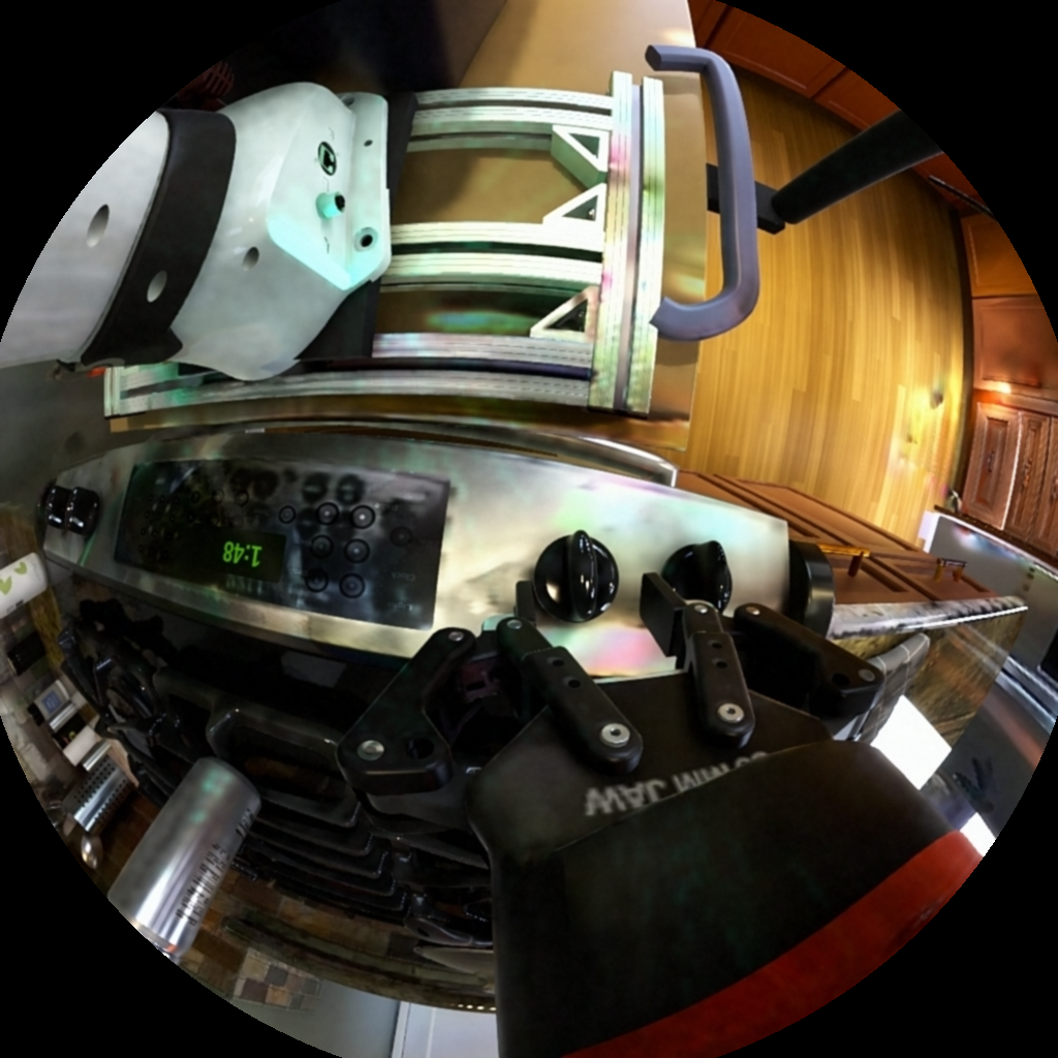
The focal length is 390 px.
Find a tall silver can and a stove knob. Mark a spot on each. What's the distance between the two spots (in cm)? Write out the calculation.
Tall silver can: at (234, 804), depth: about 15.2 cm
Stove knob: at (585, 573), depth: about 17.6 cm
Offset across the image: about 26.8 cm
Depth offset = 17.6 - 15.2 = 2.4 cm
Straight-line distance = sqrt(offset across the image^2 + depth offset^2) = sqrt(26.8^2 + 2.4^2) = 26.9 cm
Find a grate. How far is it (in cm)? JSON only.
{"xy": [392, 903], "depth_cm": 26.2}
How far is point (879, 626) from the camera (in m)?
0.196
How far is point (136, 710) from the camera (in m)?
0.221
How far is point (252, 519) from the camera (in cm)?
20.6
